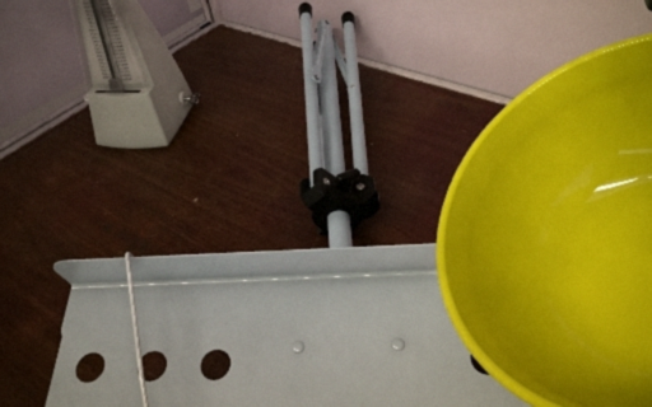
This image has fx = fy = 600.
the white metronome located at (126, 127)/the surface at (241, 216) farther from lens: white metronome located at (126, 127)
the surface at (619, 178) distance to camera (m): 0.206
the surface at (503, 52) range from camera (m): 0.641
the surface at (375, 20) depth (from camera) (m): 0.732
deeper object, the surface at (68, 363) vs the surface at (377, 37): surface at (377, 37)
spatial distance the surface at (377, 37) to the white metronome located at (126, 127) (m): 0.321
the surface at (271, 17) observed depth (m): 0.856
